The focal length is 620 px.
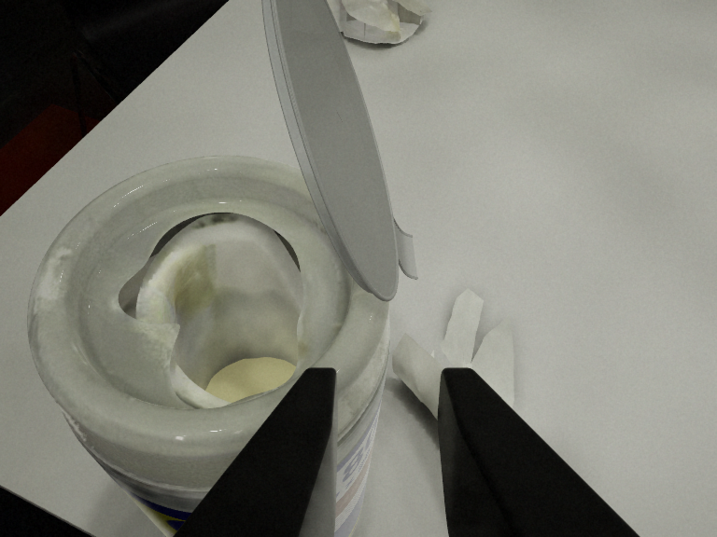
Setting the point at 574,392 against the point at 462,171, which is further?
the point at 462,171

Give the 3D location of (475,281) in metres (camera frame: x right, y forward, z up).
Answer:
(0.084, 0.443, -0.009)

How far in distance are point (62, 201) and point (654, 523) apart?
45.6 centimetres

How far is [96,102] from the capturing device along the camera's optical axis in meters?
1.608

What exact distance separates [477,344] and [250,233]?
0.763ft

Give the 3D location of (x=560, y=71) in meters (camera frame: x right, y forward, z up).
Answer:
(0.194, 0.591, 0.190)

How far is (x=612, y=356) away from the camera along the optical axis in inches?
16.22

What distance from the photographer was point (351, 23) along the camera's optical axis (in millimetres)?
612

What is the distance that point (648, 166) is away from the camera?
520 mm

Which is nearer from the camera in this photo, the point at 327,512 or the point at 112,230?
the point at 327,512

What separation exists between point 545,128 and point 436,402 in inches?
11.78

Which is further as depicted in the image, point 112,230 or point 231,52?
point 231,52

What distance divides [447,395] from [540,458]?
0.054ft

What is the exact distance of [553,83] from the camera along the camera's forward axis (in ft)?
1.901

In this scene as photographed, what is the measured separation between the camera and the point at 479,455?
0.064 meters

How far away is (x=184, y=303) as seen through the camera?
23.2 centimetres

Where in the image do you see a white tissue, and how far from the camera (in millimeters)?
(501, 378), 387 millimeters

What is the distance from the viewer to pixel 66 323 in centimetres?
16.8
